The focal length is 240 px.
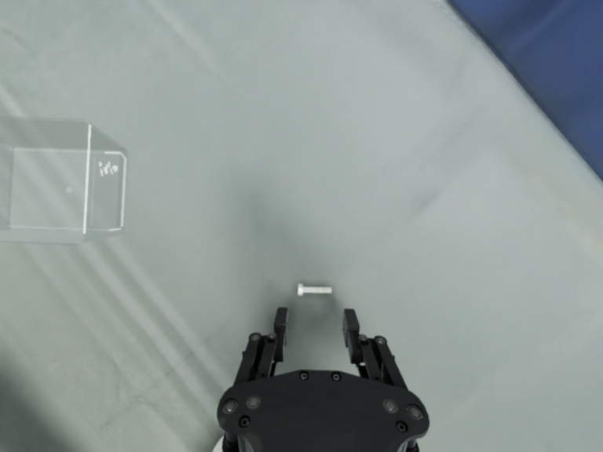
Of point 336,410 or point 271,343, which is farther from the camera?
point 271,343

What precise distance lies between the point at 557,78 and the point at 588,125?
0.052 m

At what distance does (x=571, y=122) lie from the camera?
0.224 metres

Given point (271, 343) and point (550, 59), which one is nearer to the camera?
point (271, 343)

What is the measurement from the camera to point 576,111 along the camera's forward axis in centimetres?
21.6

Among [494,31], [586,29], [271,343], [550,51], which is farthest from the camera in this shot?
[494,31]

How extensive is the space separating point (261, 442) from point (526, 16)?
0.339 meters

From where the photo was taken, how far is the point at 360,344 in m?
0.141

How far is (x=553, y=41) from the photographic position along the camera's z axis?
195mm

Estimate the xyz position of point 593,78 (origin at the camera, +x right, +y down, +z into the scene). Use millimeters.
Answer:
(232, -118, 192)

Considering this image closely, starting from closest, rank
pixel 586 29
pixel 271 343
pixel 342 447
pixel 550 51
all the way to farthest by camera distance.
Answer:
pixel 342 447, pixel 271 343, pixel 586 29, pixel 550 51

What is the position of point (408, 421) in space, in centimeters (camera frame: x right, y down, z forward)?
(4.4, 8.1, 10.0)

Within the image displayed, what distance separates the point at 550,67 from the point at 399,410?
296 mm

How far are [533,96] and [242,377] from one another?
0.344 m

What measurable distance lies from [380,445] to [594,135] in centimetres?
31.3

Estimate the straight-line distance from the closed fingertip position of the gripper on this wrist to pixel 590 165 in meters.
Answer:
0.311

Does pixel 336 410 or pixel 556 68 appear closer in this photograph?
pixel 336 410

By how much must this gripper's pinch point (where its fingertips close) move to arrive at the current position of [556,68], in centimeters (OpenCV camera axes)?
(20.8, -20.2, 3.5)

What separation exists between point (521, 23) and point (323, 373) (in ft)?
1.015

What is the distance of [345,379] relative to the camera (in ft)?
0.384

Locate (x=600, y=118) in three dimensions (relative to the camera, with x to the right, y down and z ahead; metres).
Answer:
(0.255, -0.092, 0.206)

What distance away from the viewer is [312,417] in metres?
0.101

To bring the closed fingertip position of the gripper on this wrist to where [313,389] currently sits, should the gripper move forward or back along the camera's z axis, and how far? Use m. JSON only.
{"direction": "back", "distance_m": 0.059}

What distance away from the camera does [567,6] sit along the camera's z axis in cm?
17.6

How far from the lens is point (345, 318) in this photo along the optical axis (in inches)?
6.44

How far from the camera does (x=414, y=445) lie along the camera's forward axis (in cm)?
10.8

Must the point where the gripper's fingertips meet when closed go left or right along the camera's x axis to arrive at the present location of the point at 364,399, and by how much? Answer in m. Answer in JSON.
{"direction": "right", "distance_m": 0.018}
